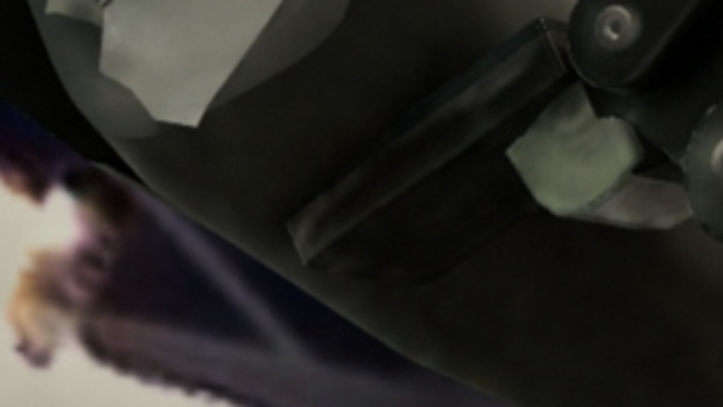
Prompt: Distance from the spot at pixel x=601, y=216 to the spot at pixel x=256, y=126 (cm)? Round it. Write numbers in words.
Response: Three centimetres

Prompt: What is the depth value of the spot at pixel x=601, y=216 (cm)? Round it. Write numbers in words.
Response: Fifty-four centimetres

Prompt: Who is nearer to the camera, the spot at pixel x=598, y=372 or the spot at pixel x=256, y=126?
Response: The spot at pixel x=256, y=126

